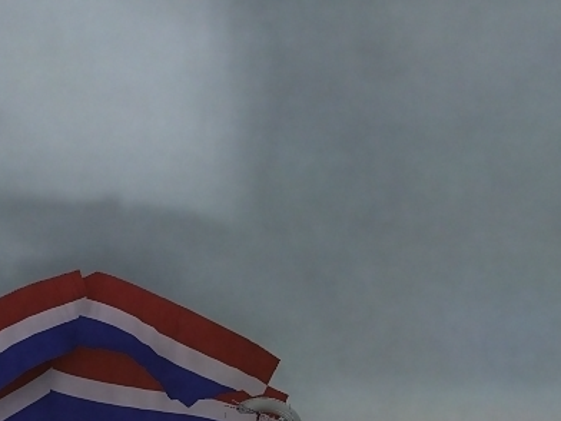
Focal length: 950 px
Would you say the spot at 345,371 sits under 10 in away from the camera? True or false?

true

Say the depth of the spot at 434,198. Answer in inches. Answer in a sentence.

The camera is 5 in from the spot at 434,198.

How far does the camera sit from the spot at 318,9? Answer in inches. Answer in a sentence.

That's 4 in.

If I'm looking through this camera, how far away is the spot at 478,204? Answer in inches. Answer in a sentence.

The spot at 478,204 sits about 5 in away.

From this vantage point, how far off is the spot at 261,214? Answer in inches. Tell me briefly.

Maybe 5 in.

